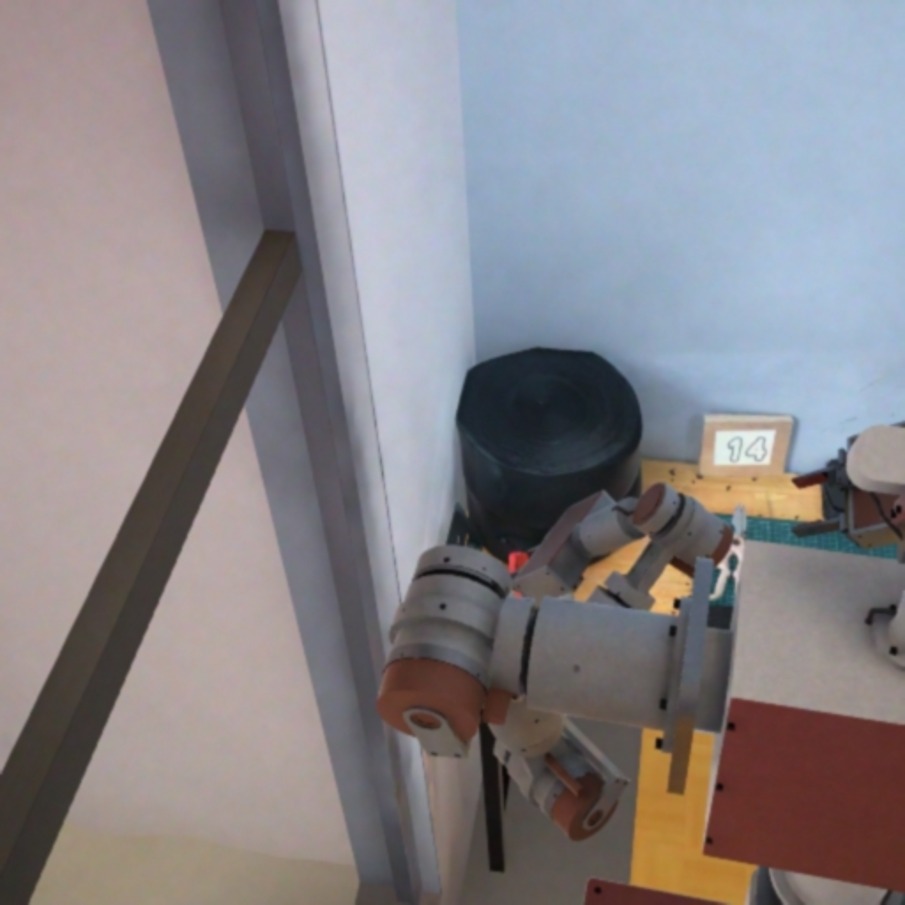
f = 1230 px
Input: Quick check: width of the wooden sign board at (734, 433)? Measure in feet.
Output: 0.4 feet
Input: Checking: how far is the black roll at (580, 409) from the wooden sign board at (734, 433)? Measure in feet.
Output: 0.9 feet
